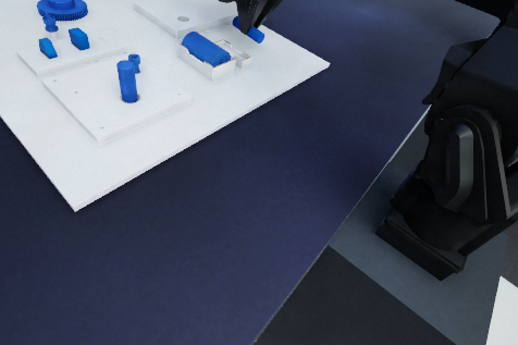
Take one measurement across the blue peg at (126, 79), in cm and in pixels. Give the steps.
Actual size ≈ 4.4 cm
Edge pixels: (124, 60), (130, 103)
Size in pixels = √((130 - 124)² + (103 - 60)²) = 43 px
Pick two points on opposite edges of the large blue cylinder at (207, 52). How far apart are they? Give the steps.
Actual size ≈ 6.1 cm
Edge pixels: (185, 37), (224, 63)
Size in pixels = √((224 - 185)² + (63 - 37)²) = 47 px
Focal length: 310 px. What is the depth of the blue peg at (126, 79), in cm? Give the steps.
Depth = focal length × actual size / size in pixels = 310 × 4.4 / 43 = 31.7 cm
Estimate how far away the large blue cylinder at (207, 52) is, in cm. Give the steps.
Depth = focal length × actual size / size in pixels = 310 × 6.1 / 47 = 40.2 cm
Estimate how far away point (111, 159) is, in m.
0.28
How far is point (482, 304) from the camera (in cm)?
25.2
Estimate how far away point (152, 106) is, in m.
0.33
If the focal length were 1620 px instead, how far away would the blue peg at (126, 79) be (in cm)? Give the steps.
Depth = focal length × actual size / size in pixels = 1620 × 4.4 / 43 = 165.8 cm
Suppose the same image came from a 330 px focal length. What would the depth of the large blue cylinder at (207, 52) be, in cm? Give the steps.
Depth = focal length × actual size / size in pixels = 330 × 6.1 / 47 = 42.8 cm
